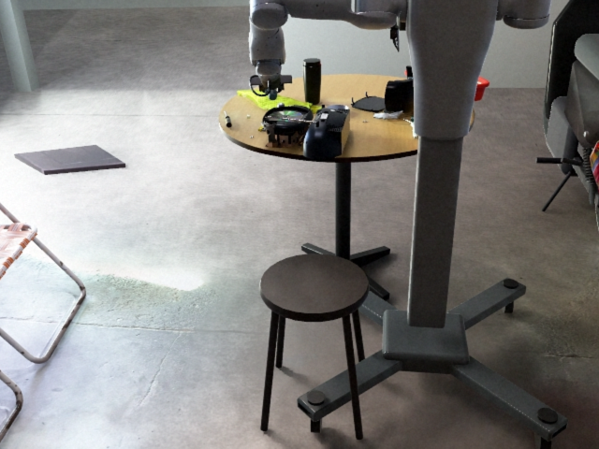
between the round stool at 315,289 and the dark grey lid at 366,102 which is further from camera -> The dark grey lid.
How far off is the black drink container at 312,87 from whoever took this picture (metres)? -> 2.48 metres.
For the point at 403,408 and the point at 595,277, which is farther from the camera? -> The point at 595,277.
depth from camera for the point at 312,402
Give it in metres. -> 1.94 metres.
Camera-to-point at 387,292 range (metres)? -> 2.63 metres.
